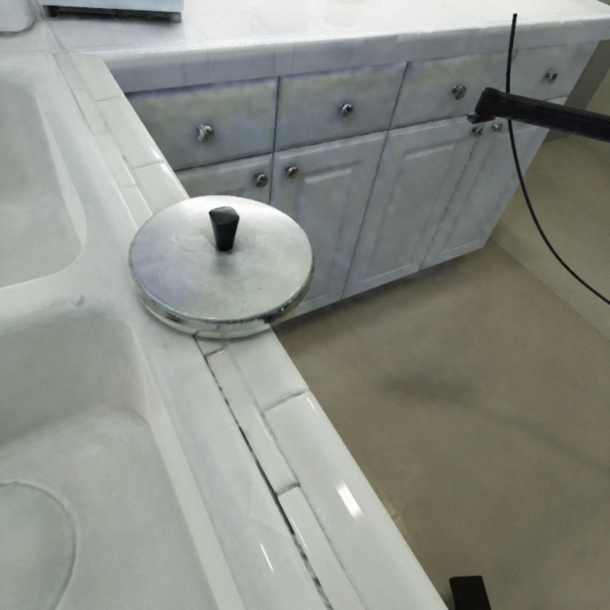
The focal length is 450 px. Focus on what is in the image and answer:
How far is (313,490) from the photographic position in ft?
0.91

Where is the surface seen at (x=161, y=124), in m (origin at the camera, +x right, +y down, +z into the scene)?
(-0.246, -0.309, 0.764)

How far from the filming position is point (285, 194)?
1031 millimetres

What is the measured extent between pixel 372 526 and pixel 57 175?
644 millimetres

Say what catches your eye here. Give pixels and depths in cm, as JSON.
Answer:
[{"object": "base cabinet door", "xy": [411, 218], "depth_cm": 137.0}]

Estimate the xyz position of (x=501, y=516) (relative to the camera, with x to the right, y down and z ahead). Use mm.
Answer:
(525, 566, 1192)

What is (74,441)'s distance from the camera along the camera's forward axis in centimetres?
47.0

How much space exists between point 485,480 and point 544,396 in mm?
398

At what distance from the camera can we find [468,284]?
177.3 centimetres

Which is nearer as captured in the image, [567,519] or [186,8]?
[186,8]

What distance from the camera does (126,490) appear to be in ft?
1.47

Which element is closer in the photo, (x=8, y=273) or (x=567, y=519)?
(x=8, y=273)

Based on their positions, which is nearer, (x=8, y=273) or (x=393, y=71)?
(x=8, y=273)

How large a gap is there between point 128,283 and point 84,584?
0.27 meters

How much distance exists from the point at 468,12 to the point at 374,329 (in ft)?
3.08

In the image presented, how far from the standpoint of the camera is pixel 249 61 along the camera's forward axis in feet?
2.42

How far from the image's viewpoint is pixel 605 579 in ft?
3.68

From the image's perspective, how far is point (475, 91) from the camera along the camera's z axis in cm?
111.2
